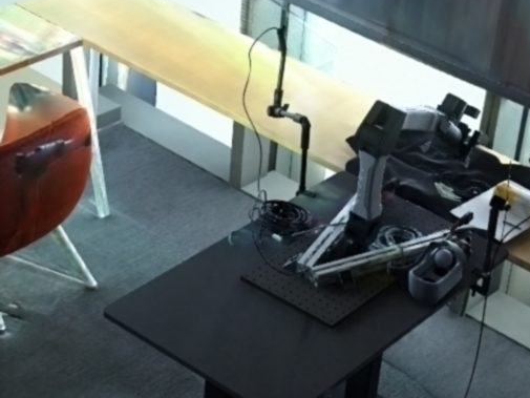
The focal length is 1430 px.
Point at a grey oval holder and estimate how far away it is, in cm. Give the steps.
Location: (426, 270)
Endpoints: (407, 288), (453, 242)
Apparent size = sqrt((453 - 407)^2 + (288 - 242)^2) = 65 px
Real size: about 17.5 cm
Depth = focal length * real size / apparent size = 1430 * 17.5 / 65 = 385.0 cm
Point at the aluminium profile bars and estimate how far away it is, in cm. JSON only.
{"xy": [353, 263], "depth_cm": 376.0}
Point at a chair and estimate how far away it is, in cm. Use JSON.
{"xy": [60, 151], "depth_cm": 452.9}
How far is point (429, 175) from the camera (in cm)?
432.6
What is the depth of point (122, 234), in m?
5.172
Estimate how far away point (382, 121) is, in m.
3.741
